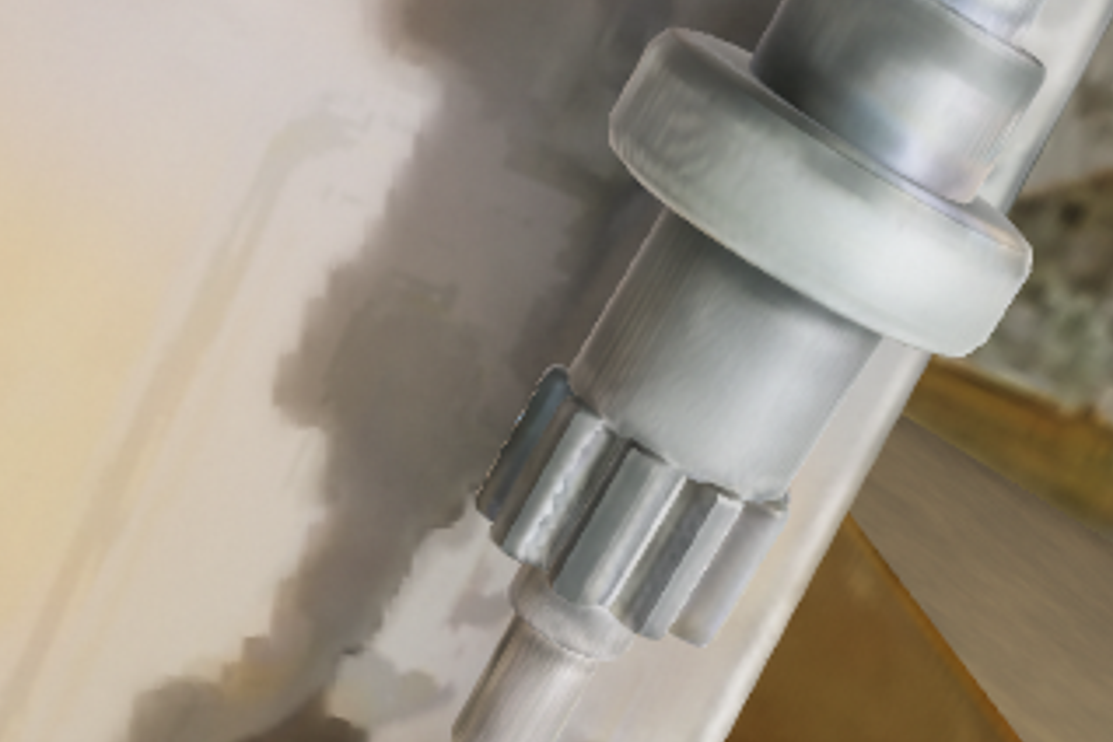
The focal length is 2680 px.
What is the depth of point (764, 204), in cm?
24.0
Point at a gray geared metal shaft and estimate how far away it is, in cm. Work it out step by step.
Pixel: (887, 162)
Endpoints: (627, 83), (976, 346)
Span in pixels = √((976 − 627)² + (346 − 83)²) = 437 px
Physical span ≈ 4.1 cm
Depth = focal length × physical span / span in pixels = 2680 × 4.1 / 437 = 25.1 cm
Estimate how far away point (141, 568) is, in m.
0.287
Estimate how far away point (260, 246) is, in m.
0.275
